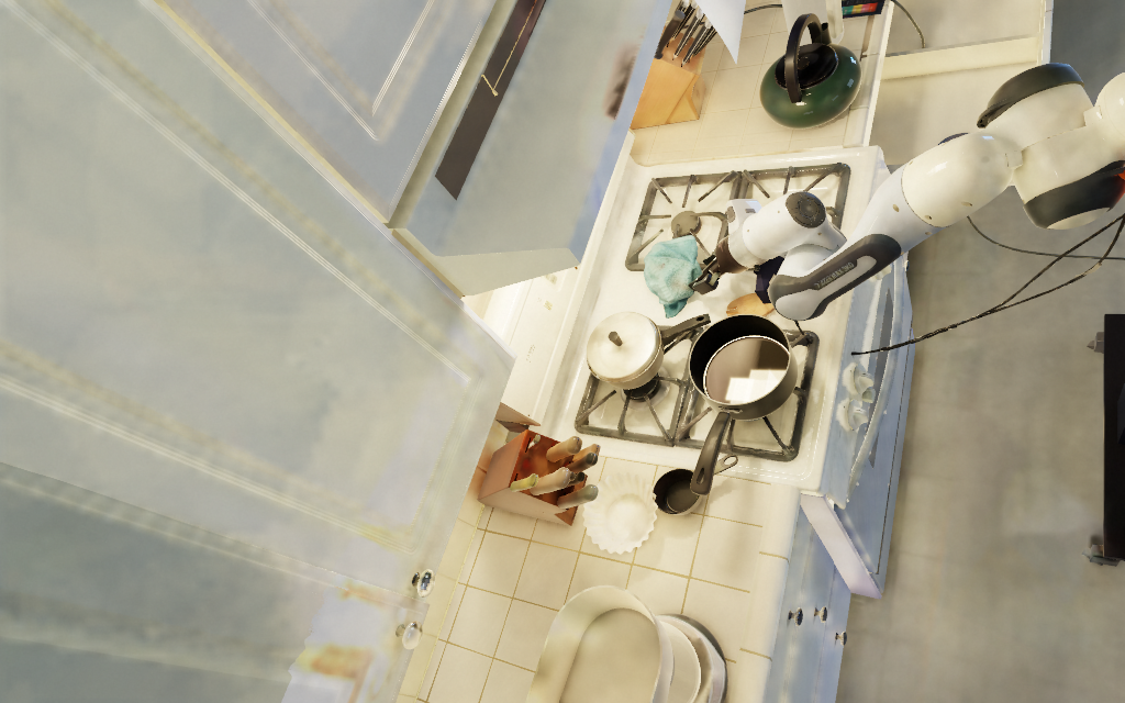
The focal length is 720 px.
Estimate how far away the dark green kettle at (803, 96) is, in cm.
150.0
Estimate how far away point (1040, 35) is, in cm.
157.1
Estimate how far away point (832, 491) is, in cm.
125.3
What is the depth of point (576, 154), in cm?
89.6
